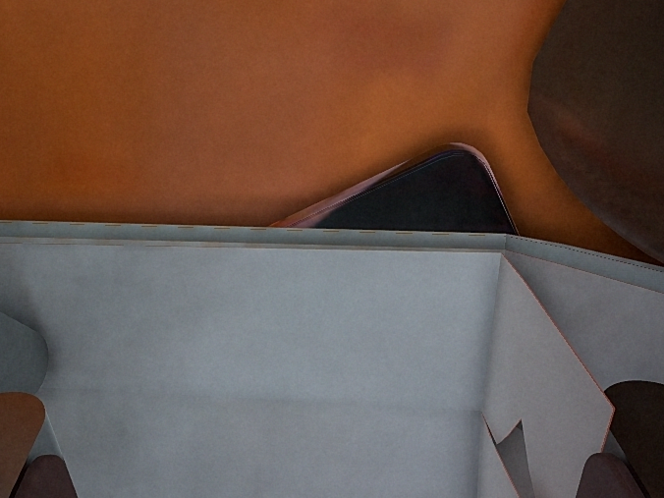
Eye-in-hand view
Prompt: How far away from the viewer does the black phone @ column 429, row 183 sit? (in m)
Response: The black phone @ column 429, row 183 sits about 0.144 m away.

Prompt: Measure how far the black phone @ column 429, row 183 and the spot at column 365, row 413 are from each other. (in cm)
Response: It comes to 7.6 cm.

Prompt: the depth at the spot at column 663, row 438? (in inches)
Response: Roughly 3.8 in.

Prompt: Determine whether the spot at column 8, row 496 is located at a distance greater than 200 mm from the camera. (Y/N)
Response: N.

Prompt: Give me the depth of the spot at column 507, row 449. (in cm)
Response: Approximately 17.2 cm.

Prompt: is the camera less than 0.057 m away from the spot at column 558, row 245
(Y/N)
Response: N.

